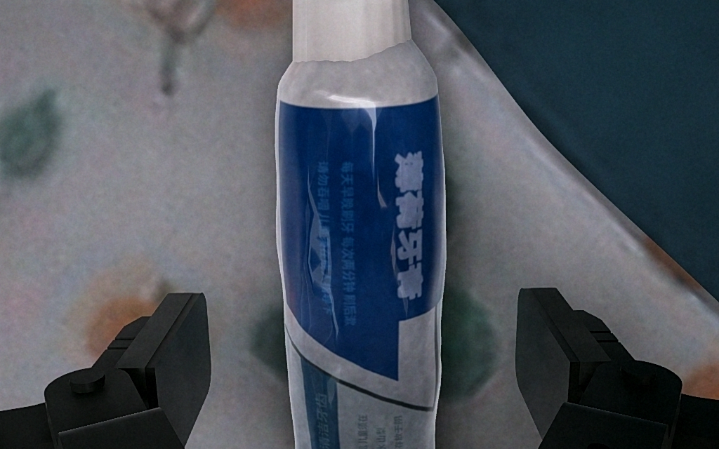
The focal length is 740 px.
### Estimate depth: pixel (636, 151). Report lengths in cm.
18.9 centimetres.

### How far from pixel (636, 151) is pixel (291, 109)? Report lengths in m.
0.093 metres.

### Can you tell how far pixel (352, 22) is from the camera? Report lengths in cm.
14.6 centimetres.

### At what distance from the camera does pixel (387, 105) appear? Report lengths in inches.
5.8 inches.

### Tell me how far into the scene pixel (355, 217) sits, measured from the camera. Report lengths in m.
0.155 metres.

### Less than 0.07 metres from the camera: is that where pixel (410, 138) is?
No.

